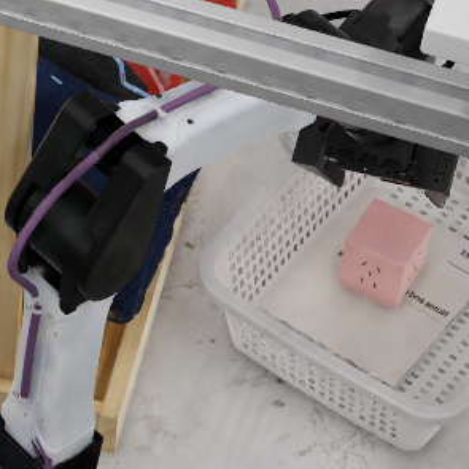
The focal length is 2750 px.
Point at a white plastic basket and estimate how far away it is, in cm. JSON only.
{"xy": [213, 283], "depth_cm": 234.2}
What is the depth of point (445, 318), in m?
2.448
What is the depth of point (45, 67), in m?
2.188
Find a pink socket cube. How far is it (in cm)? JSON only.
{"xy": [369, 251], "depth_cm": 241.9}
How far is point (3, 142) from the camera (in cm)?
211.9
